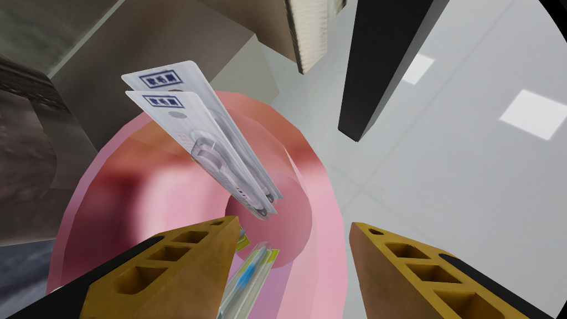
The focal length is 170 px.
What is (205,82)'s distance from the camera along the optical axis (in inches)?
4.16

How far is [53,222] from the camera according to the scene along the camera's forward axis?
6.60 inches

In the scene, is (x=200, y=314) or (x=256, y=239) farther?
(x=256, y=239)

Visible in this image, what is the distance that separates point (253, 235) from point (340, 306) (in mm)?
227

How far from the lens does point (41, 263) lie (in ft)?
0.588

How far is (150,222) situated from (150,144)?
92mm

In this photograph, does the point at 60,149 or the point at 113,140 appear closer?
the point at 113,140

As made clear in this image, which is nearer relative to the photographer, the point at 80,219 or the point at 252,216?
the point at 80,219

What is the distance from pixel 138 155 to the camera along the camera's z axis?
6.20 inches

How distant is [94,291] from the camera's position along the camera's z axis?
4.2 cm

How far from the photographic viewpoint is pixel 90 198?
0.141 m

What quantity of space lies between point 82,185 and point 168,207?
0.080m

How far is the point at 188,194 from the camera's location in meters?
0.229

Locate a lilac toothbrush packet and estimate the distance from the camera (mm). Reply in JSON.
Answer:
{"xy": [208, 156], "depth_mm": 124}

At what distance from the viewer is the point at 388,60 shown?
127 millimetres

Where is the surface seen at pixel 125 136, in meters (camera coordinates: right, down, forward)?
(-0.134, -0.020, 0.143)

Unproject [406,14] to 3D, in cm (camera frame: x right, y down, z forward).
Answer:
(7.1, -8.4, 9.7)

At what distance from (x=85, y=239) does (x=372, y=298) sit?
0.213 meters
